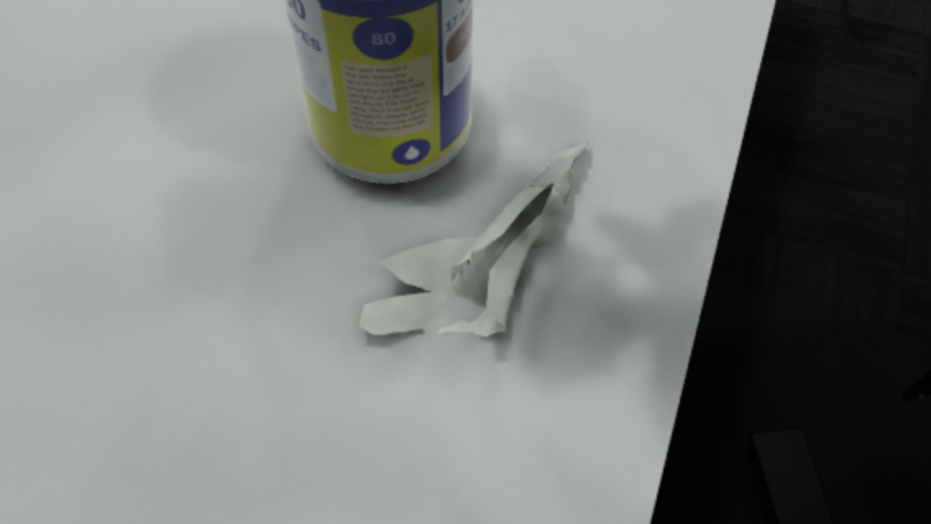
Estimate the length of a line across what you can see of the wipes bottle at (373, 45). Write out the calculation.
Real size: about 10.4 cm
Edge pixels: (294, 50), (472, 41)
Size in pixels = sqrt((472 - 294)^2 + (50 - 41)^2) = 178 px
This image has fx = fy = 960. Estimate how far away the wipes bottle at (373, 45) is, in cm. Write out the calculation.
Distance from the camera = focal length * real size / size in pixels = 960 * 10.4 / 178 = 56.1 cm
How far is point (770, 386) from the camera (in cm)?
133.8
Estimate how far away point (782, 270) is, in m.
1.45
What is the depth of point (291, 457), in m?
0.52
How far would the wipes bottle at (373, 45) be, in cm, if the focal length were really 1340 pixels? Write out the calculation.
Distance from the camera = focal length * real size / size in pixels = 1340 * 10.4 / 178 = 78.3 cm
